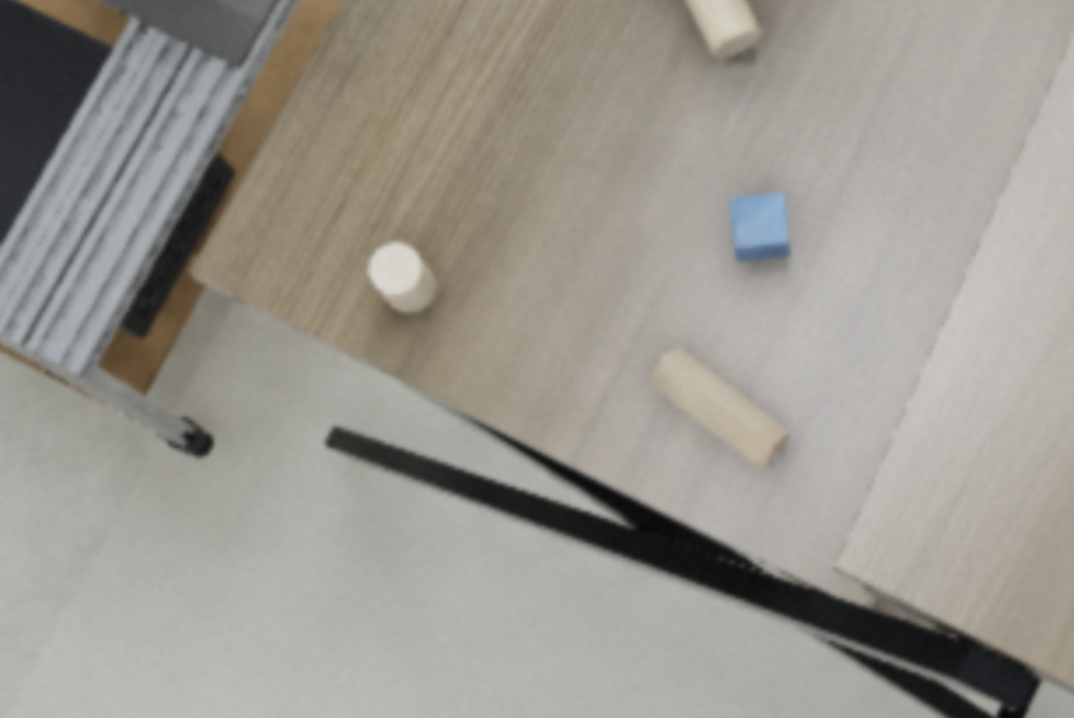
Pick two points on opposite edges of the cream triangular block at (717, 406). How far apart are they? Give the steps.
Real size ≈ 8.2 cm
Opposite edges: (658, 361), (776, 452)
Size in the image = sqrt((776 - 658)^2 + (452 - 361)^2) = 149 px
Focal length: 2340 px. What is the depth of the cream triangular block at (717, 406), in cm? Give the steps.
Depth = focal length * real size / size in the image = 2340 * 8.2 / 149 = 128.8 cm
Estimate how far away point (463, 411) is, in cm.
131.0
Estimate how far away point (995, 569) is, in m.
1.124
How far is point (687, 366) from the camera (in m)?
1.288
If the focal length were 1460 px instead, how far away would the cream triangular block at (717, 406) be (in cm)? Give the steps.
Depth = focal length * real size / size in the image = 1460 * 8.2 / 149 = 80.3 cm
